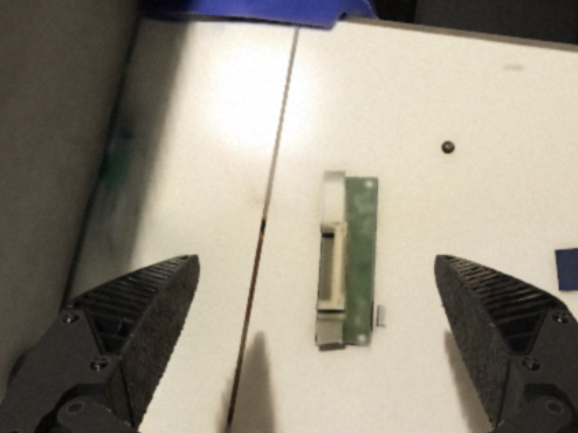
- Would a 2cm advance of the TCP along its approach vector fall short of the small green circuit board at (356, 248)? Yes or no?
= yes
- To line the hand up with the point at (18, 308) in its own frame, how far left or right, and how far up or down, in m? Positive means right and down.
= (-0.146, 0.043)
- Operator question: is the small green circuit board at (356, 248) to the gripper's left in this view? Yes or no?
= no
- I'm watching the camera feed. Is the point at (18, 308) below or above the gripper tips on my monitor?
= below
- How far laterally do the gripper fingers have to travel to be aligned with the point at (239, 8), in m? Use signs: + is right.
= -0.048
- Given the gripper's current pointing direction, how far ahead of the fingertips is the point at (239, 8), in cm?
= 12.9
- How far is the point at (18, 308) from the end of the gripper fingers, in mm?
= 153
